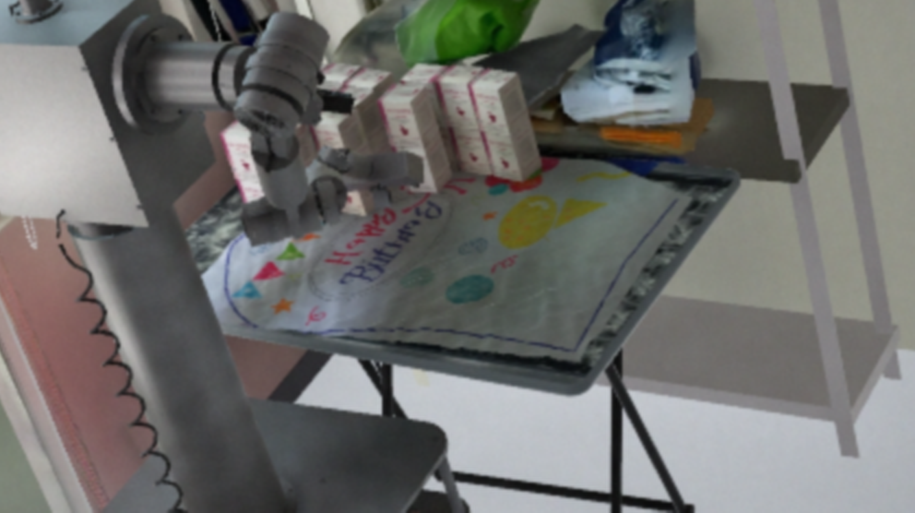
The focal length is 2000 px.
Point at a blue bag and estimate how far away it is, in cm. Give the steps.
Location: (623, 53)
Opposite edges: (598, 37), (696, 37)
Size in the image = 696 - 598 = 98 px
True size: about 18.0 cm
Depth = focal length * true size / size in the image = 2000 * 18.0 / 98 = 367.3 cm
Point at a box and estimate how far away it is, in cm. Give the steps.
Location: (514, 158)
Opposite edges: (489, 159), (537, 147)
Size in the image = sqrt((537 - 489)^2 + (159 - 147)^2) = 49 px
True size: about 8.6 cm
Depth = focal length * true size / size in the image = 2000 * 8.6 / 49 = 351.0 cm
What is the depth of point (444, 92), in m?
3.473
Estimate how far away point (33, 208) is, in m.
2.883
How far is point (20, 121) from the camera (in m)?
2.784
